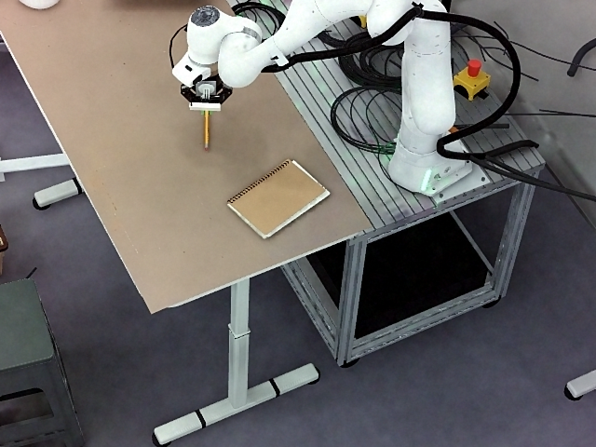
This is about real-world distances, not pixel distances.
* **pixel (474, 439) to pixel (386, 96) dist:** 3 feet
* **pixel (214, 334) camera depth:** 15 feet
* **pixel (474, 439) depth from viewpoint:** 15 feet
* **estimated depth of pixel (261, 406):** 15 feet
